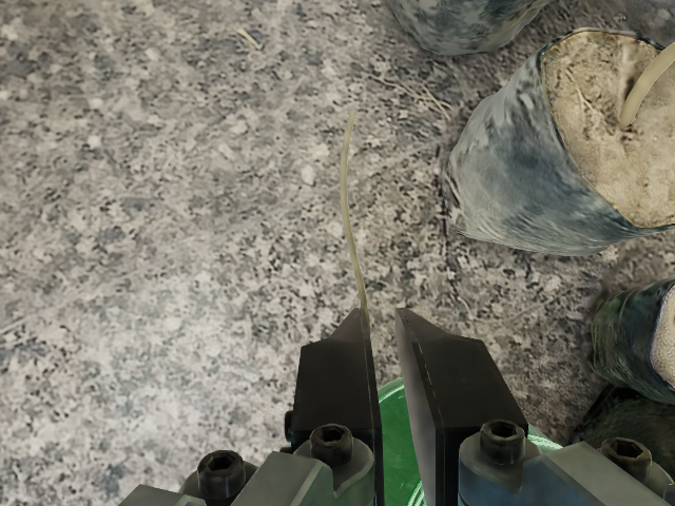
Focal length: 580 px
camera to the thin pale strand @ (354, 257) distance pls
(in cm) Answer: 13.8
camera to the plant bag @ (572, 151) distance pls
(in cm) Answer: 27.4
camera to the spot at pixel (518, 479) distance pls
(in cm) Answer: 6.5
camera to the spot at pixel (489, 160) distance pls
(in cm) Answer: 33.0
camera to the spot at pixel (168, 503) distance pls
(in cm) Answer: 5.4
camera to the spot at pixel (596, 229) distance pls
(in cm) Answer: 29.2
